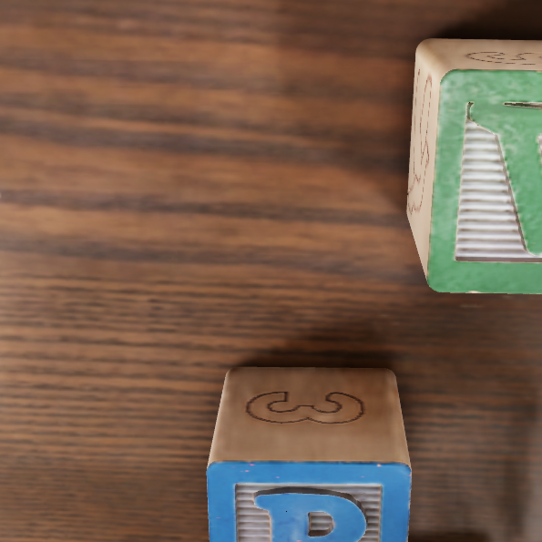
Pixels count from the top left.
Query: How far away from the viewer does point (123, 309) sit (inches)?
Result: 6.1 inches.
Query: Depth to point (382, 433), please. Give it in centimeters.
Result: I'd say 13.6 centimeters.
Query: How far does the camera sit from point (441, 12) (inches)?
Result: About 5.3 inches.
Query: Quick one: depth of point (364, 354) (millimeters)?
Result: Roughly 156 millimeters from the viewpoint.
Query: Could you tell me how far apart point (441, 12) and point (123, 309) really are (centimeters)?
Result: 7.2 centimeters
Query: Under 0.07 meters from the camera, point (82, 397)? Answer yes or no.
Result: no
